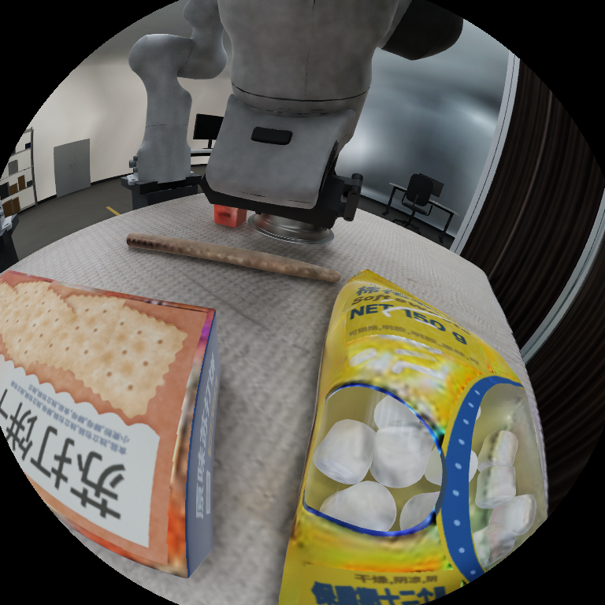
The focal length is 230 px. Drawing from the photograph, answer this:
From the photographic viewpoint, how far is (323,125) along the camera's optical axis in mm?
93

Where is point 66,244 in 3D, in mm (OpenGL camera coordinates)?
(-314, 77, -173)

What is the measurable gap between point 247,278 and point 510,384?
8.59 inches

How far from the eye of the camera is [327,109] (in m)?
0.088

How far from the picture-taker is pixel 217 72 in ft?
1.035

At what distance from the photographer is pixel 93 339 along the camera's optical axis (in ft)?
0.191

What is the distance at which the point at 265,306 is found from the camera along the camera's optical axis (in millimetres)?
171

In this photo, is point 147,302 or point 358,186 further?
point 358,186

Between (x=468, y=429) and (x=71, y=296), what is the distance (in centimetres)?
18.5

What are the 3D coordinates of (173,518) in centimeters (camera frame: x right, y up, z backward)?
(-3.0, -5.1, -2.9)

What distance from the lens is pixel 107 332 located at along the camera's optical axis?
0.206 feet

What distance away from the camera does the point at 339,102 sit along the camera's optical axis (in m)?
0.085

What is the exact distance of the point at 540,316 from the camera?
1.226ft

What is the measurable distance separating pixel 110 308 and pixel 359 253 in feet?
0.949

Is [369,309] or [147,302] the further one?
[369,309]

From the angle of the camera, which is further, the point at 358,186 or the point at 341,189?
the point at 358,186

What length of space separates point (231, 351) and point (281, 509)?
0.093 m

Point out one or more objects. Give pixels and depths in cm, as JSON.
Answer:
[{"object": "wooden stick", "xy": [175, 245], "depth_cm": 19.3}]
